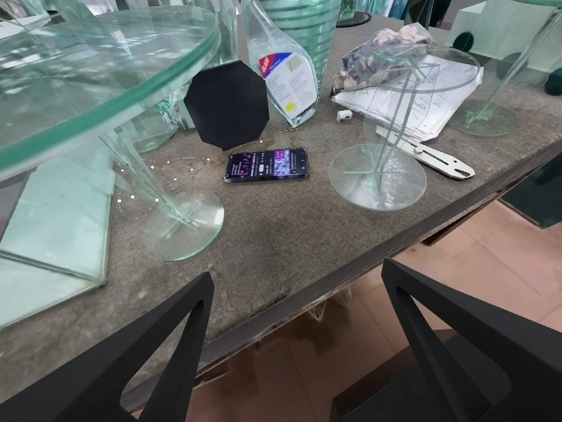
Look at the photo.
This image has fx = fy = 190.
The distance of the clear green glass stand seen at (x=386, y=115) from the smartphone seen at (x=250, y=167) is about 22.1 cm.
The clear spray bottle seen at (x=291, y=101) has a depth from the camera of 38.6 cm.
The grey utility knife seen at (x=429, y=161) appears at a camera distance of 31.3 cm.
From where the picture was taken, the smartphone seen at (x=250, y=167) is about 34.8 cm away.
For the black octagonal slab seen at (x=227, y=117) versus the clear green glass stand seen at (x=386, y=115), closer to the camera is the clear green glass stand.
The distance from the black octagonal slab seen at (x=227, y=117) to the spot at pixel (x=383, y=376) is 88.8 cm.
